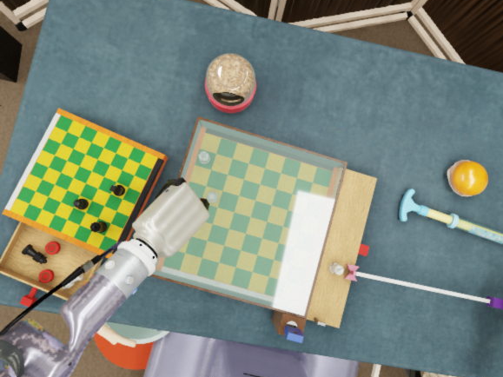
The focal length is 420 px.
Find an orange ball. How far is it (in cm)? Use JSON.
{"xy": [466, 175], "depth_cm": 90.6}
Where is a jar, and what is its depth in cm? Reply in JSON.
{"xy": [238, 76], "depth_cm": 82.4}
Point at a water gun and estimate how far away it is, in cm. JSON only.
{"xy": [501, 239], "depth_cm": 93.2}
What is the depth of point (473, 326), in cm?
93.1
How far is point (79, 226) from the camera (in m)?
0.82
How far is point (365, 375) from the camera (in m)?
1.60
